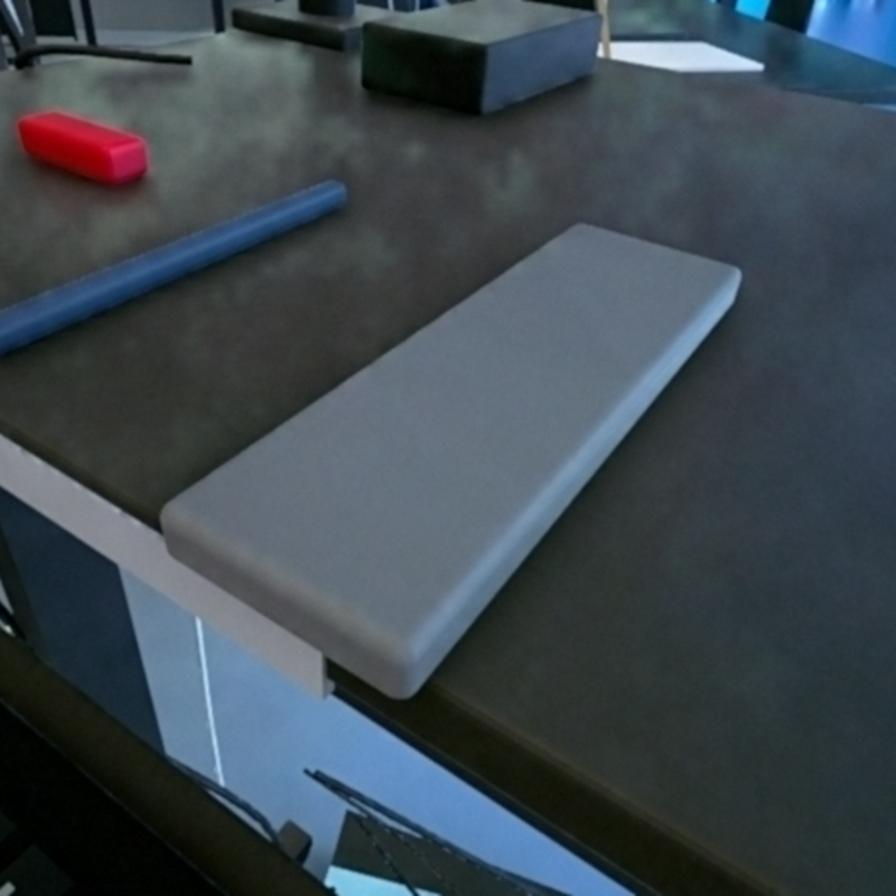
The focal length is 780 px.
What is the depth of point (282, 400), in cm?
16.9
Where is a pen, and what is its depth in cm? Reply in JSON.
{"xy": [201, 252], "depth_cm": 21.4}
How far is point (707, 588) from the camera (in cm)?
13.2
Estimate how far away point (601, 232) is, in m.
0.223
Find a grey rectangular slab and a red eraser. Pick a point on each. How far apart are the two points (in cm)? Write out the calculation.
Grey rectangular slab: at (535, 360), depth ≈ 16.5 cm
Red eraser: at (109, 161), depth ≈ 25.9 cm
Offset across the image ≈ 14.8 cm
Depth offset = 25.9 − 16.5 = 9.4 cm
Distance = √(offset across the image² + depth offset²) = √(14.8² + 9.4²) = 17.5 cm
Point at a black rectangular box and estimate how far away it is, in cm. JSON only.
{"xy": [537, 44], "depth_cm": 37.3}
